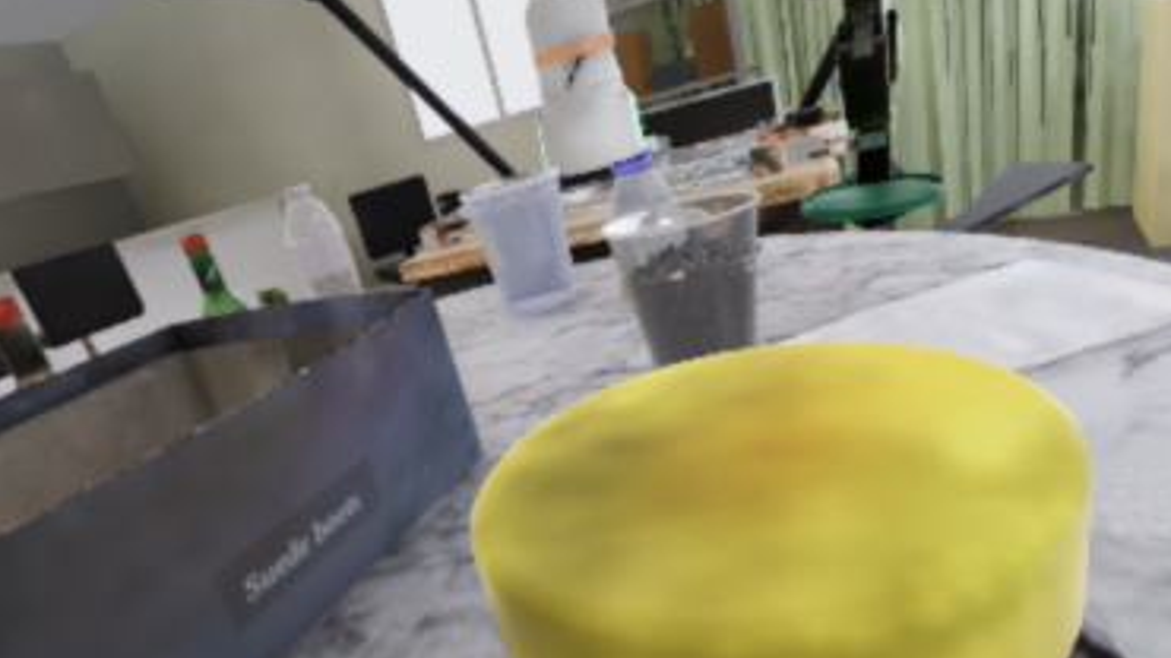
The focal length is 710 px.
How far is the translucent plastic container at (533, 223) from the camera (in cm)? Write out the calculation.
Real size ≈ 13.5 cm
Opposite edges: (510, 187), (546, 309)
Apparent size = sqrt((546 - 510)^2 + (309 - 187)^2) = 127 px
Distance from the camera = focal length * real size / apparent size = 710 * 13.5 / 127 = 75.5 cm
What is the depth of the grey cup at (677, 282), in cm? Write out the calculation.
Real size ≈ 7.7 cm
Opposite edges: (626, 294), (755, 264)
Apparent size = sqrt((755 - 626)^2 + (294 - 264)^2) = 132 px
Distance from the camera = focal length * real size / apparent size = 710 * 7.7 / 132 = 41.4 cm
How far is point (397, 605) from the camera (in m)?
0.347
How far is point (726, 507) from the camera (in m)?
0.061
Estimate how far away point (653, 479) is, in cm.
6.9
